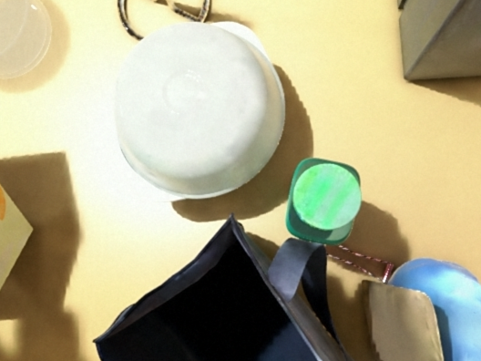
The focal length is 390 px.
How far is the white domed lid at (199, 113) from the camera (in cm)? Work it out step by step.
True span ≈ 19.0 cm
Edge pixels: (199, 22), (199, 198)
Apparent span = 198 - 22 = 176 px
Depth = focal length · true span / apparent span = 390 · 19.0 / 176 = 42.1 cm
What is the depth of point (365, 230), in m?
0.524
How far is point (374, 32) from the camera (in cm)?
54.6
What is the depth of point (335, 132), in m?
0.538
